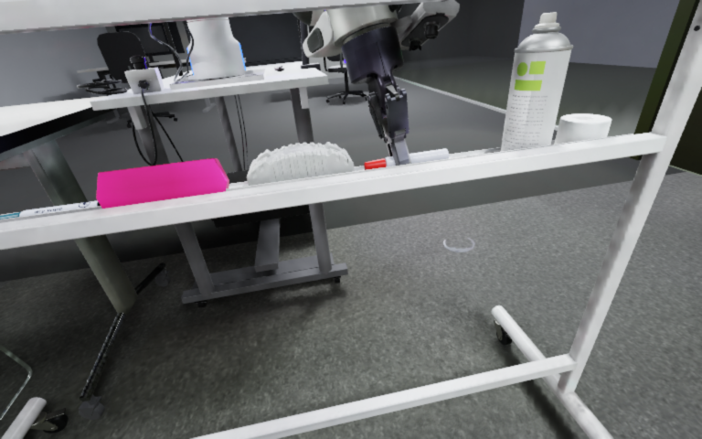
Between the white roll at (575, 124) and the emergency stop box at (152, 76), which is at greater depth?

The emergency stop box

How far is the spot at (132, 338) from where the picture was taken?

1112 mm

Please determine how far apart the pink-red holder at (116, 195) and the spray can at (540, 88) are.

541 mm

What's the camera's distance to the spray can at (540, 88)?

418 mm

